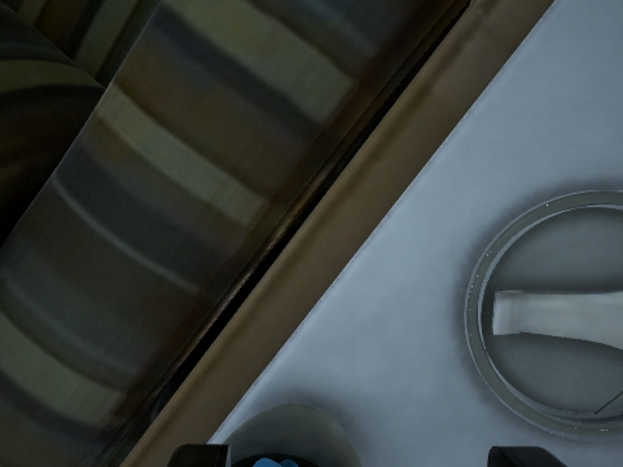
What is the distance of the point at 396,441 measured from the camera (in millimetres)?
219

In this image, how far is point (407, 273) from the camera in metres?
0.213

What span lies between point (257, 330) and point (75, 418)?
11.9 centimetres

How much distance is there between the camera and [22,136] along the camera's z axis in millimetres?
316

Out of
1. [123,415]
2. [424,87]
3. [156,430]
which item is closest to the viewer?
[424,87]

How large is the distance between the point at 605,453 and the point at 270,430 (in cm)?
13.4

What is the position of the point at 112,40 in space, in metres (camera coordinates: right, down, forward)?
(-0.172, -0.166, 0.459)

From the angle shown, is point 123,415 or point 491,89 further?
point 123,415

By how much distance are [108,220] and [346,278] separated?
0.434ft

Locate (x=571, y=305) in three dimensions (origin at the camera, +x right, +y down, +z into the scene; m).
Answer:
(0.093, 0.026, 0.200)

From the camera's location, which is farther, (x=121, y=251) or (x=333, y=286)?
(x=121, y=251)

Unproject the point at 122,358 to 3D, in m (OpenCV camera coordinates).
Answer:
(-0.100, 0.067, 0.276)

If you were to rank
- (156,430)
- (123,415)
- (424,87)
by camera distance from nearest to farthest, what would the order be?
(424,87)
(156,430)
(123,415)

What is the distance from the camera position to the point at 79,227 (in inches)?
10.75

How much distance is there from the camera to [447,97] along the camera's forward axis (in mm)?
241

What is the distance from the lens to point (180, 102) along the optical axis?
10.31 inches

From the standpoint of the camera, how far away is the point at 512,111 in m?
0.206

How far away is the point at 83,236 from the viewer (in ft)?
0.893

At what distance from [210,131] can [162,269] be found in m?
0.073

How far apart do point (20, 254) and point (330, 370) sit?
18.3 centimetres

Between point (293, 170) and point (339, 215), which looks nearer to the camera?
point (339, 215)

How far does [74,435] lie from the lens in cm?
28.4

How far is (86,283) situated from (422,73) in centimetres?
19.4
